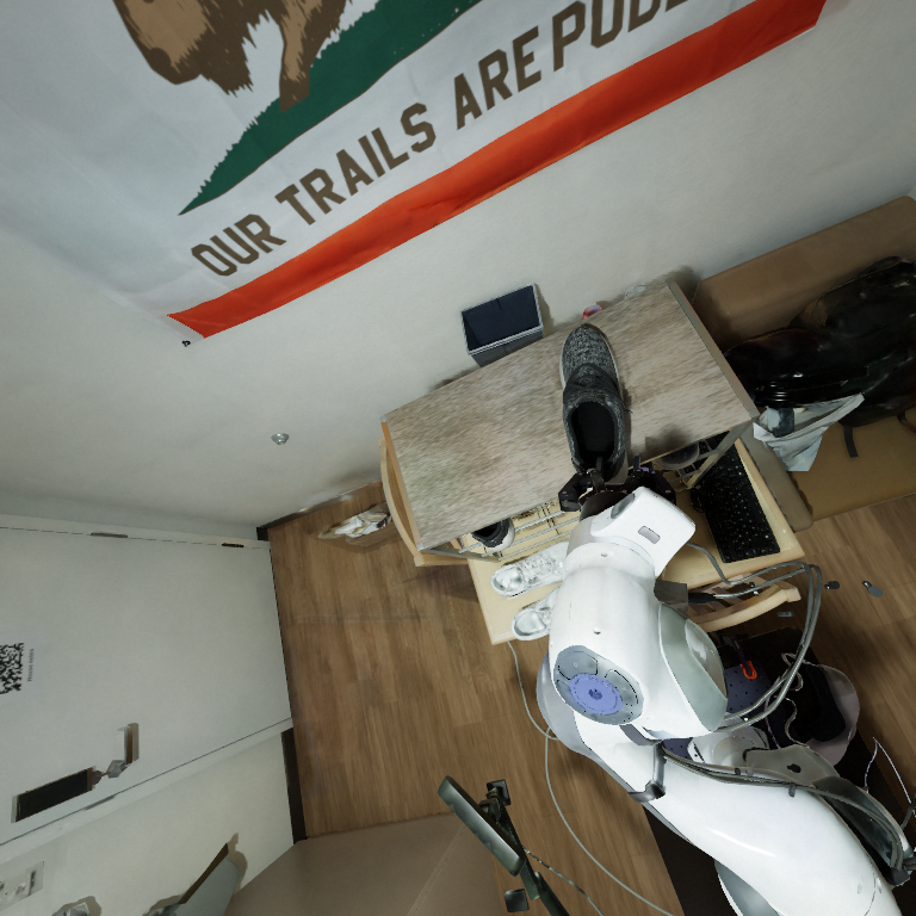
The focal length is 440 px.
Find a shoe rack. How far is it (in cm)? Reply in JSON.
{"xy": [460, 431], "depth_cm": 86.3}
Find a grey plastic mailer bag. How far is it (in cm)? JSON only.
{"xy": [788, 433], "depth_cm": 127.9}
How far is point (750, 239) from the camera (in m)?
1.320
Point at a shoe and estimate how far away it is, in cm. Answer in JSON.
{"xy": [598, 435], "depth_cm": 75.4}
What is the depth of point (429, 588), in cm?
224.2
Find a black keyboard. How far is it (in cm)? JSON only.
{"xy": [731, 493], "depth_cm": 122.7}
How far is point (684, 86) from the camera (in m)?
0.827
